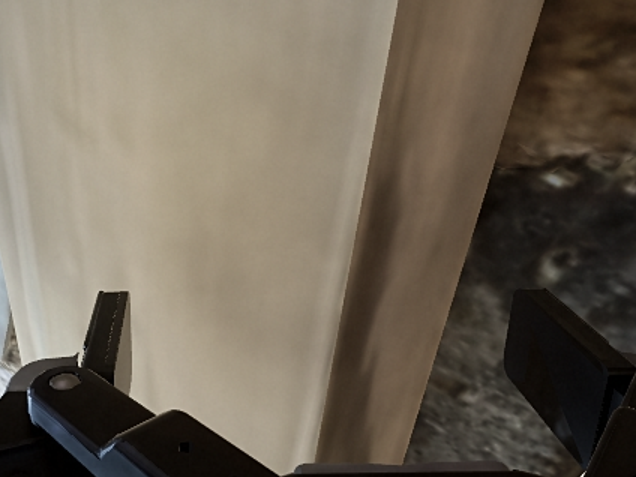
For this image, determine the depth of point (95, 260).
Around 0.200 m

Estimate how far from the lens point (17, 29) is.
Around 0.175 m

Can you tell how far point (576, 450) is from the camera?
Around 0.140 m

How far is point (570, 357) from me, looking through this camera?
Around 0.142 m

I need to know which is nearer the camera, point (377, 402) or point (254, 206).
Point (254, 206)

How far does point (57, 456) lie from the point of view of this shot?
Around 0.101 m

